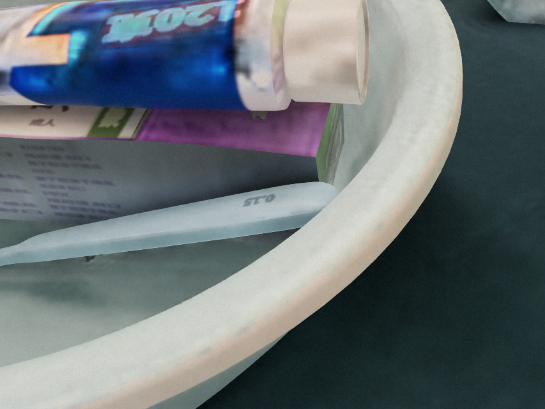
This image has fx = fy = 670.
The depth of the light blue toothbrush at (134, 229) is 20.4 cm.
From pixel (69, 176) to the light blue toothbrush at (134, 229) it is 2.6 cm.
Pixel (322, 78) appears at a camera distance of 17.4 cm.
Along the camera's viewing axis, pixel (181, 405) is 18.6 cm out.
The depth of pixel (69, 176) is 20.7 cm.
Seen from the camera, pixel (18, 55) lies at a depth of 19.0 cm.
